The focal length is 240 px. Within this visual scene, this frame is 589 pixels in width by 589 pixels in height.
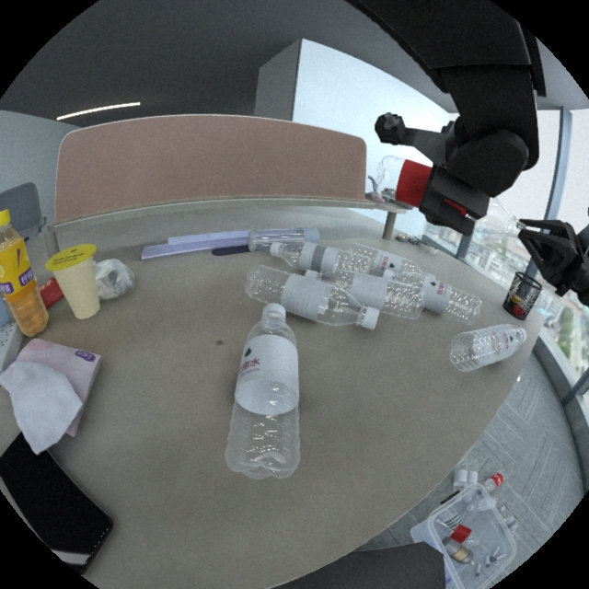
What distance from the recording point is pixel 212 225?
0.750m

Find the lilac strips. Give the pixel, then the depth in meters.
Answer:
(181, 247), 0.535 meters

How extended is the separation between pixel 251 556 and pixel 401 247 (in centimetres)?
85.1

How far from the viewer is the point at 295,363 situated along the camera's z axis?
0.757ft

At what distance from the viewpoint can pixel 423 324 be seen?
38.4 cm

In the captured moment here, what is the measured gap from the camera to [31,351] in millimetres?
172

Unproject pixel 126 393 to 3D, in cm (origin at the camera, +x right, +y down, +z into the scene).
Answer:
(-18.7, 11.0, 21.0)

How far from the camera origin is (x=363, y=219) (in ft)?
3.509

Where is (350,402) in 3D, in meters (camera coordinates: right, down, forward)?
(0.061, 0.118, 0.244)

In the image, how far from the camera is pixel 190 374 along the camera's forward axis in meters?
0.253

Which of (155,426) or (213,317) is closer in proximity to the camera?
(155,426)

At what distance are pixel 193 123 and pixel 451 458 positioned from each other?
2.220 ft

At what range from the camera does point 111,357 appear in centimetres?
24.7

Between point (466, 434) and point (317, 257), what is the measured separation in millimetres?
393

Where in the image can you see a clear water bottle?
(261, 374)

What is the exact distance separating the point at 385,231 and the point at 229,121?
619mm

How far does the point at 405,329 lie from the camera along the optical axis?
36.9cm

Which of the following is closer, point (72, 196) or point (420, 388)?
point (420, 388)

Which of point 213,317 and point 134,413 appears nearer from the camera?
point 134,413

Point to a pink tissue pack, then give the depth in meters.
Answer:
[41,397], 0.129 meters
